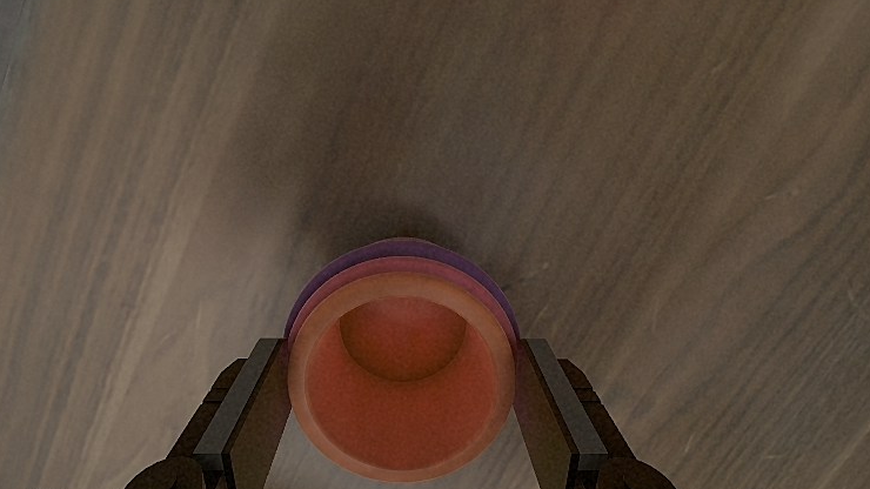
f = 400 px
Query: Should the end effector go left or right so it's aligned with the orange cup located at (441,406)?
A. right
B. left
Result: A
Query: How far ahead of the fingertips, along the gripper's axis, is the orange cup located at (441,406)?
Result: 10 mm.
